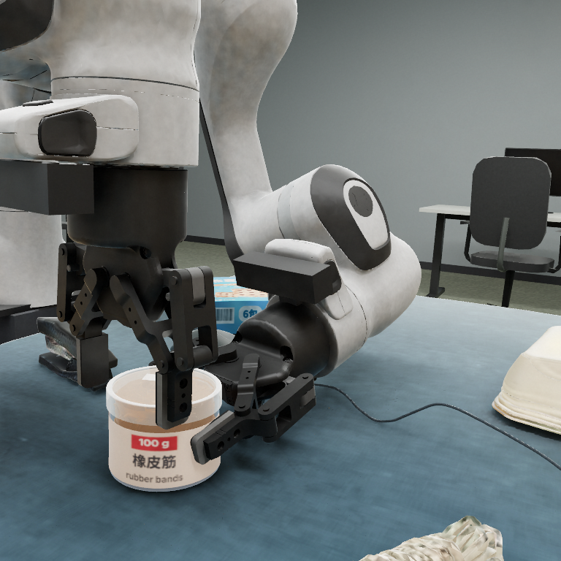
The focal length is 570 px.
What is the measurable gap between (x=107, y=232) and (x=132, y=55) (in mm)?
100

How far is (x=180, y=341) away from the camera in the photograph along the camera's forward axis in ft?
1.088

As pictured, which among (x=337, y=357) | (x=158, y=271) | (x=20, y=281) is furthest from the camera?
(x=20, y=281)

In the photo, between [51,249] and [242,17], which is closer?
[242,17]

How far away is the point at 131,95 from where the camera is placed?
314mm

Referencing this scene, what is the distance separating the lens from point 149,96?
0.318m

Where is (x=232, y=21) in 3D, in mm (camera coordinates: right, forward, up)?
(-45, 538, 244)

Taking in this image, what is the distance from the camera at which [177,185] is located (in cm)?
35.0

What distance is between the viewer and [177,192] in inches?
13.85

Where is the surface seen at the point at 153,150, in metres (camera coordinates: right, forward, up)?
(-0.073, 0.325, 0.074)

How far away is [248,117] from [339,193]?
0.169 meters

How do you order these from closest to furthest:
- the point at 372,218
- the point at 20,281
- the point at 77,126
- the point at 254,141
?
the point at 77,126 < the point at 372,218 < the point at 254,141 < the point at 20,281

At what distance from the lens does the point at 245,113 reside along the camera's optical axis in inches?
24.74

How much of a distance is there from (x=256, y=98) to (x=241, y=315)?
28.2cm

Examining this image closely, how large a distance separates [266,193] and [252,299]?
0.579 feet

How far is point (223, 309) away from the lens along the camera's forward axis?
2.480 ft

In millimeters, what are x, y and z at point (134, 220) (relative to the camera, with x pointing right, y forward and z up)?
(-85, 335, 35)

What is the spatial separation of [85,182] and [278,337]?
22.5 cm

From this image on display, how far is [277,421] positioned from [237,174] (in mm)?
302

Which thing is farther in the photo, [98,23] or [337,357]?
[337,357]

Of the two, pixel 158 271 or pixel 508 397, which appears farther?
pixel 508 397

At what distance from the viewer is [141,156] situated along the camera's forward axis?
323 millimetres

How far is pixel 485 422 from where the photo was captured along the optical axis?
1.470 ft
